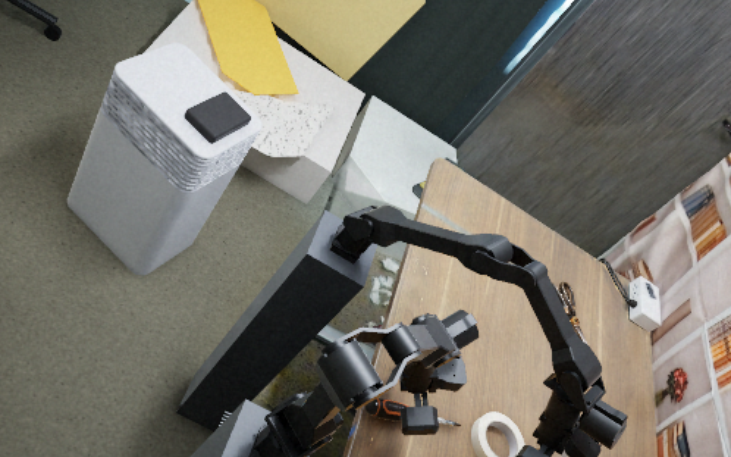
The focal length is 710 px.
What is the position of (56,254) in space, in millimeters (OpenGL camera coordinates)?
(-929, -79, -2145)

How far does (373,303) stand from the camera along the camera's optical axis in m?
2.681

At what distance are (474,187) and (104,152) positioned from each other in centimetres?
104.7

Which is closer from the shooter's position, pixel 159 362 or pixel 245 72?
pixel 159 362

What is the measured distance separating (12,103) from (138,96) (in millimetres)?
786

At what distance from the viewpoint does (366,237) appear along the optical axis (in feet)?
4.700

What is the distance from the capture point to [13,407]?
1.844 meters

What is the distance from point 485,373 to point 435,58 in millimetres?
1793

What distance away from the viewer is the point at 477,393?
1.489 meters

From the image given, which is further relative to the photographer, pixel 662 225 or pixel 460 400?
pixel 662 225

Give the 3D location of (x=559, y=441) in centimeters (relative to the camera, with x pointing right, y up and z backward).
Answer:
(34.7, -38.0, -127.8)

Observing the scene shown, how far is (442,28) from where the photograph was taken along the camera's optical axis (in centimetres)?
290.3

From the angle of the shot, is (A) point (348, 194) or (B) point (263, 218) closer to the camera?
(B) point (263, 218)

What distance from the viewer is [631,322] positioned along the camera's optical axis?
1913mm

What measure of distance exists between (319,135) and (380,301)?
0.676 m

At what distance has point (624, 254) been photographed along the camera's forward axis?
2164 mm

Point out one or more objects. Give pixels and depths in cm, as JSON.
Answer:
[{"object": "masking tape", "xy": [477, 438], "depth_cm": 139.3}, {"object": "white tapered box", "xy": [153, 185], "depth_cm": 198.9}, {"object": "white power strip box", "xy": [646, 309], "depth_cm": 189.8}]

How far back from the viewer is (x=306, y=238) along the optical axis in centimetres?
159.8
